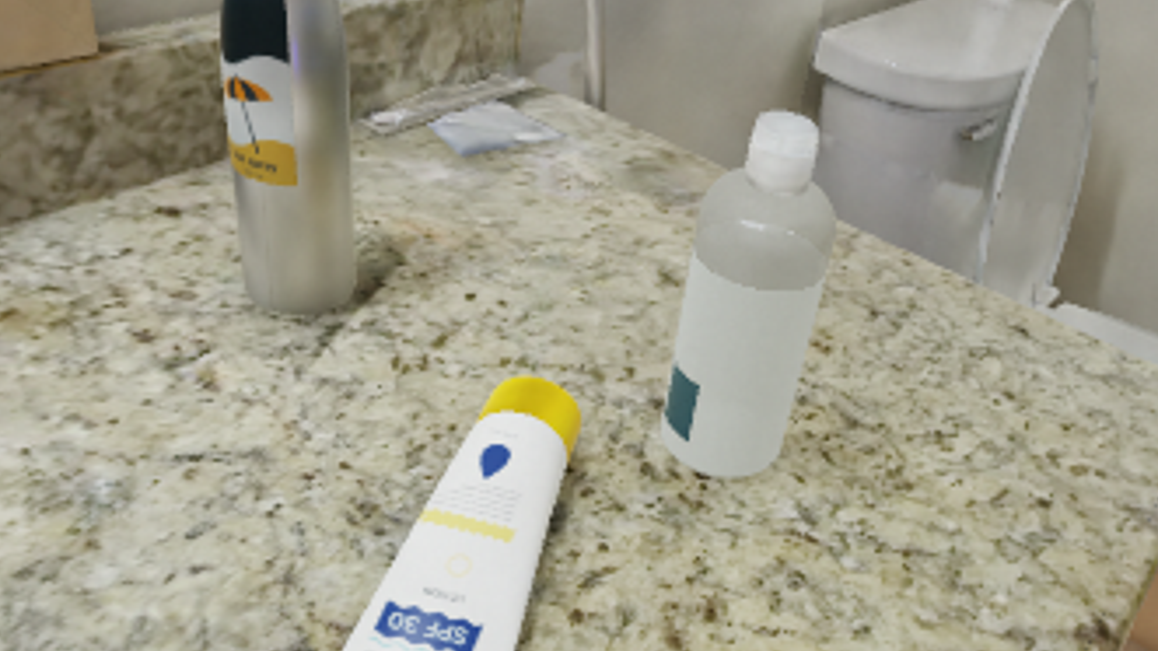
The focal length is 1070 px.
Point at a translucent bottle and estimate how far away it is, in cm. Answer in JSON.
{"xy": [743, 253], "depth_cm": 41.5}
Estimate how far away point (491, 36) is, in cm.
77.4
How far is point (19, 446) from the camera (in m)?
0.422
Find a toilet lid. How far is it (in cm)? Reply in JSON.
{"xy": [1012, 243], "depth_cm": 135.5}
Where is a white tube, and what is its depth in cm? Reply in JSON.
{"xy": [442, 617], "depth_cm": 37.3}
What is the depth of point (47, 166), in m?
0.544
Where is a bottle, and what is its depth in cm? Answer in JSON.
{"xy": [295, 8], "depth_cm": 44.4}
